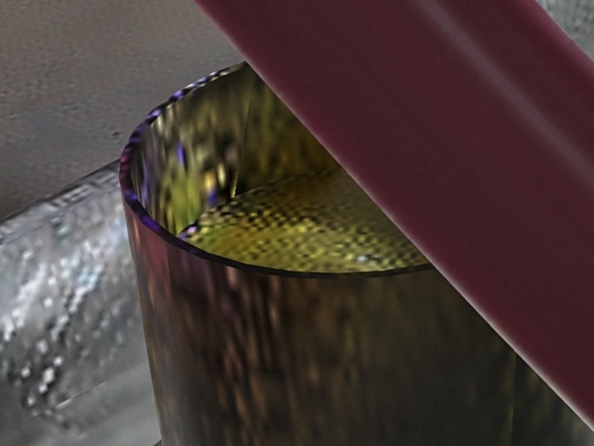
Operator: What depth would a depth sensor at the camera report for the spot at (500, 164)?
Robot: 0.351m or so.
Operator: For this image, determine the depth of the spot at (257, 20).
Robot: About 0.362m from the camera.
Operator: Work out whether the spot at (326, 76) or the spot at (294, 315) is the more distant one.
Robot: The spot at (294, 315) lies farther out.
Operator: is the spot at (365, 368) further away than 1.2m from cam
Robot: Nope
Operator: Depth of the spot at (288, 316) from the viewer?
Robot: I'd estimate 0.506m.
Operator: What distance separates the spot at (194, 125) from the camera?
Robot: 0.557m, roughly.
